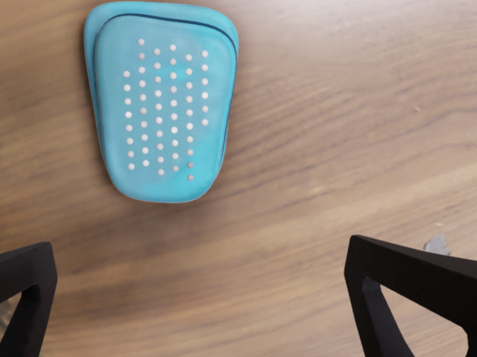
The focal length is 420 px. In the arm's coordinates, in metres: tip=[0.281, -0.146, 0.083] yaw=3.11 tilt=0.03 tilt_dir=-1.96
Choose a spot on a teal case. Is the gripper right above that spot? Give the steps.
Teal case: at (157, 101)
Where the gripper would land: (198, 185)
Gap right in the image ≈ -0.017 m
Gap up in the image ≈ 0.035 m
Image right, in the arm's axes = (cos(yaw), sin(yaw)) = (cos(3.11), sin(3.11)) = (-1.000, 0.032)
Image up, in the arm's axes = (-sin(yaw), cos(yaw)) = (-0.032, -1.000)
Move = gap right × image right + gap up × image up = -0.017 × (-1.000, 0.032) + 0.035 × (-0.032, -1.000) = (0.016, -0.036) m
Target = tip + move = (0.281, -0.146) + (0.016, -0.036) = (0.297, -0.182) m
Length of the move = √(0.016² + (-0.036)²) = 0.039 m
Lined up (within 0.02 m)? 0.039 ≥ 0.02, so no
